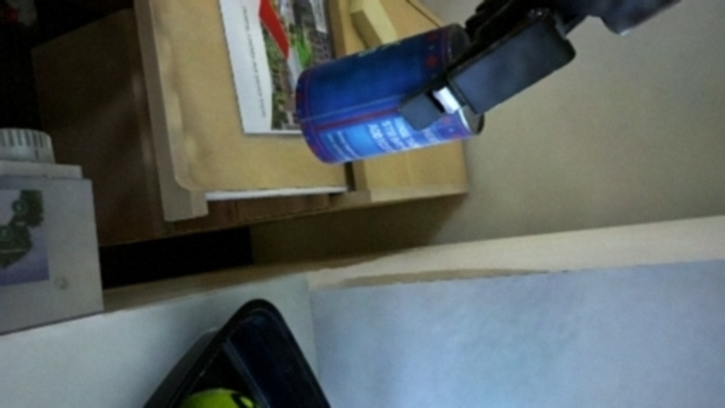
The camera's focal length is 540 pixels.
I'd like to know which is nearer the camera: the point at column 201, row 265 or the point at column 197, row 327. the point at column 197, row 327
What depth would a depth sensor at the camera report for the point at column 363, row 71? roughly 34.9 cm
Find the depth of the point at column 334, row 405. roughly 49.0 cm
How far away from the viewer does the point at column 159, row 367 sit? roughly 33.3 cm
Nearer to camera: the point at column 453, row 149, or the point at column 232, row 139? the point at column 232, row 139
